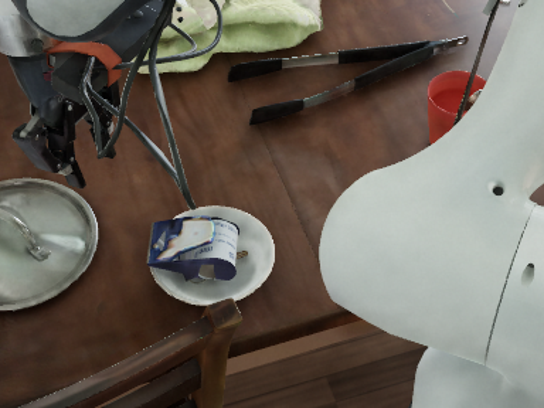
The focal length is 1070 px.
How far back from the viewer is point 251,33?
1423 mm

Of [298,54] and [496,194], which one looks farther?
[298,54]

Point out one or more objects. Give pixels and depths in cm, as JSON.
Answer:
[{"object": "silver pot lid", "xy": [9, 235], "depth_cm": 121.9}]

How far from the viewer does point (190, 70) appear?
4.606 ft

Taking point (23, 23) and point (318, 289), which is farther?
point (318, 289)

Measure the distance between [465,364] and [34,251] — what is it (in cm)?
59.9

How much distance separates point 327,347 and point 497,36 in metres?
0.79

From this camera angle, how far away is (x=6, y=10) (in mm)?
983

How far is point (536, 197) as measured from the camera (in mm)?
1258

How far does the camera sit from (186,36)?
110.3cm

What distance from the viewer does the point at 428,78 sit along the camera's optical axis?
139.6 cm

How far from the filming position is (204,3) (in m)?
1.43

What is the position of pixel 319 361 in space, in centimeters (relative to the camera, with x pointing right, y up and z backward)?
(8.9, -29.5, -200.7)

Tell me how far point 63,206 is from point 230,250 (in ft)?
0.75

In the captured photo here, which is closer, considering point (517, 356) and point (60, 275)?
point (517, 356)

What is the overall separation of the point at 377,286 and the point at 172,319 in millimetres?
520

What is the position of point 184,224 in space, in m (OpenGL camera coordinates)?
(-0.094, -0.022, -1.160)

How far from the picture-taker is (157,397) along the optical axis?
1.04 meters
